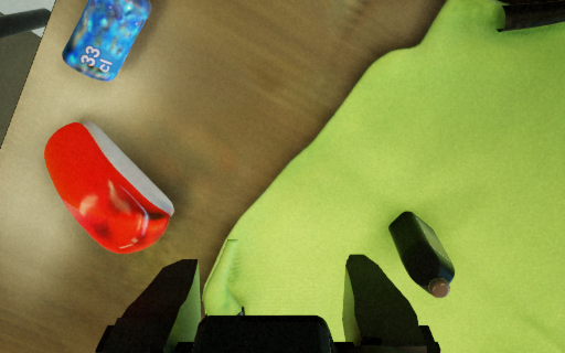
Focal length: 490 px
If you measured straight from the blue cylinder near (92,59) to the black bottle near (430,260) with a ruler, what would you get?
6.2in
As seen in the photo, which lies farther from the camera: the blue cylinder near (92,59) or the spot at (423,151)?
the spot at (423,151)
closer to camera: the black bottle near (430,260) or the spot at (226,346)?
the spot at (226,346)
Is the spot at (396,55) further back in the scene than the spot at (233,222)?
nope
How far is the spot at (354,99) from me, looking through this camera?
8.4in
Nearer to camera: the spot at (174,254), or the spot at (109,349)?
the spot at (109,349)
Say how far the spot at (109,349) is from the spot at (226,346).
1.8in
